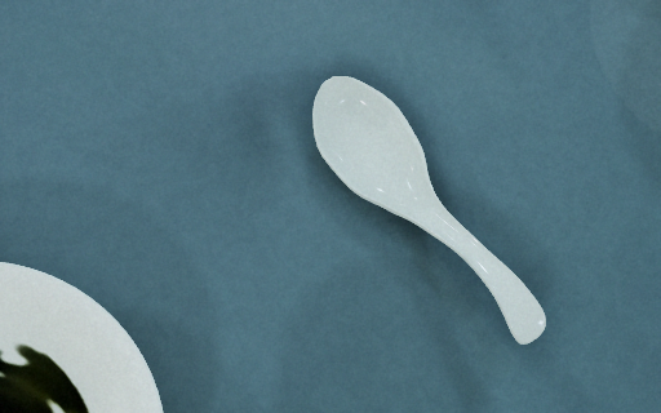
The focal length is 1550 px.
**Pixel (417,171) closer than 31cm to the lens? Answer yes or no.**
no

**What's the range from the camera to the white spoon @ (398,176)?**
The white spoon @ (398,176) sits about 53.0cm away.

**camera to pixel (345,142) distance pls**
Roughly 53.4cm.

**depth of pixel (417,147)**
52.9cm from the camera.

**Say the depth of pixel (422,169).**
Close to 52.6cm.

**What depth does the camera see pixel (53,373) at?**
48.4cm from the camera.

